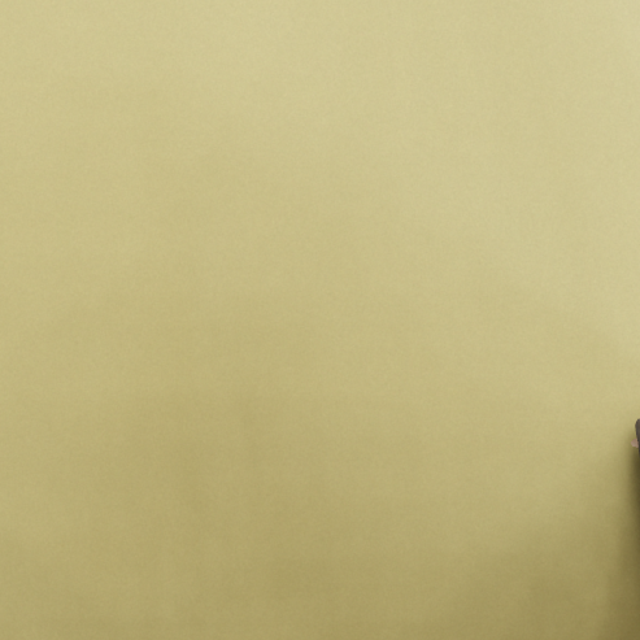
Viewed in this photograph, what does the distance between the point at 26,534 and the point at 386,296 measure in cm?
2.8

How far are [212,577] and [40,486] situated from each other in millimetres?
12

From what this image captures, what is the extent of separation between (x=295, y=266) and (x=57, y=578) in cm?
2.5

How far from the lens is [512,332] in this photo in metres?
0.04

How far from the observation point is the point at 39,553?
33 millimetres

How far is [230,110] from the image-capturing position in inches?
1.65

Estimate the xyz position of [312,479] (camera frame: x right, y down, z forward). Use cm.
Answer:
(-0.1, 1.0, 3.6)

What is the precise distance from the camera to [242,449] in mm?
36

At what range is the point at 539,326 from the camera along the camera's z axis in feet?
0.13

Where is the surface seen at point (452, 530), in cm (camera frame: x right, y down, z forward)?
(0.8, 1.3, 3.6)

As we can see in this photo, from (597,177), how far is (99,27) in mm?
39

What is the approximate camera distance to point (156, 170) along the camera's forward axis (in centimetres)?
4.0

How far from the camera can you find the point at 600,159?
0.04m

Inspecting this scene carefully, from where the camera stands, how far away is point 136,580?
0.03m

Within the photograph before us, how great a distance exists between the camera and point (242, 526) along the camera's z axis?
3.4cm

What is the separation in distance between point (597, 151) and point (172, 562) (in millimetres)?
42

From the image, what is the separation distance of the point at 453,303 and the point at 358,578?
0.02 meters

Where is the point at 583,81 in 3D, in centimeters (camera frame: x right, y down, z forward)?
(2.0, -1.8, 4.6)
